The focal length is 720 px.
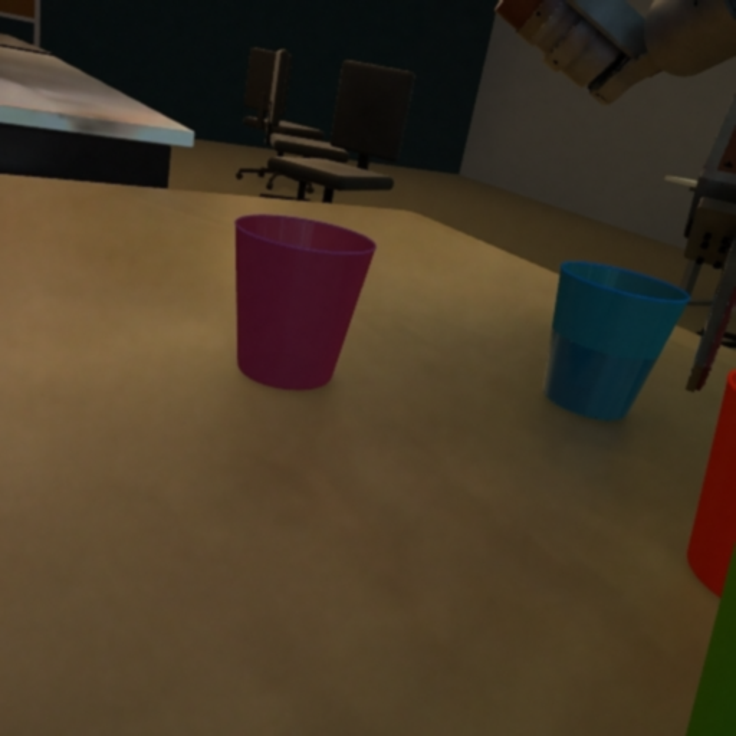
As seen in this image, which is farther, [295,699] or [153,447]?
[153,447]

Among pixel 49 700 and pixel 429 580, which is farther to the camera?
pixel 429 580

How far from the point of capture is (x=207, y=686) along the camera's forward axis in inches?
7.86

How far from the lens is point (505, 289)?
71.5cm

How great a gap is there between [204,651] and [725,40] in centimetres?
53.9

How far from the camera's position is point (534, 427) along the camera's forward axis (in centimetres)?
40.9

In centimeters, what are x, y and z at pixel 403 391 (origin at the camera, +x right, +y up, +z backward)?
(2.1, -1.4, -42.2)

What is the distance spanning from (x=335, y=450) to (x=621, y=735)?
171mm

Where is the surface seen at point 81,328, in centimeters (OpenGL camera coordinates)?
(-16.7, 2.3, -41.9)

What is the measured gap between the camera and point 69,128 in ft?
3.624

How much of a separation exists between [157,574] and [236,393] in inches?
5.92

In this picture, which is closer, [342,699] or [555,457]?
[342,699]

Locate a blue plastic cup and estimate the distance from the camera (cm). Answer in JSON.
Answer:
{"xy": [614, 316], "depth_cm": 40.6}

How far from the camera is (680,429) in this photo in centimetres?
45.1

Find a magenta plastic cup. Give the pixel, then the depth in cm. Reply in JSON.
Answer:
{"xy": [315, 269], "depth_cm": 35.8}

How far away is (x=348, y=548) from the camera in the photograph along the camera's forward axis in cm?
27.1

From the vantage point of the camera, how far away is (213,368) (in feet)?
1.317

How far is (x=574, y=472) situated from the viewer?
14.42 inches

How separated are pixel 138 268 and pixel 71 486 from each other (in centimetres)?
30.8
